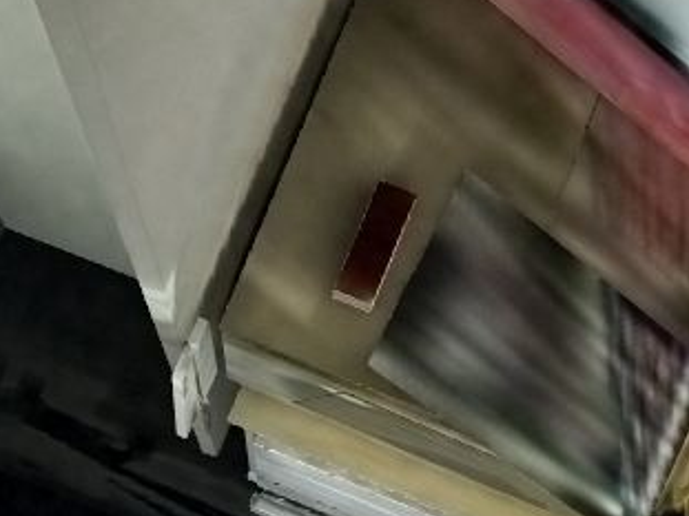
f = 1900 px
Input: Distance from camera: which is greater, the dark grey rectangle near (566, 339) or point (180, 131)?
Output: the dark grey rectangle near (566, 339)
Input: Can you tell how far the box near (630, 198) is from the camera (feet)?
Output: 7.7 feet
Input: I want to know how far point (484, 195) is from the camera. Measure in feet.
Output: 7.7 feet
Input: How far from the camera would you say point (601, 209) is (feet)?
Output: 7.7 feet
Input: distance camera point (353, 173)
Measure in feet.
Output: 7.7 feet
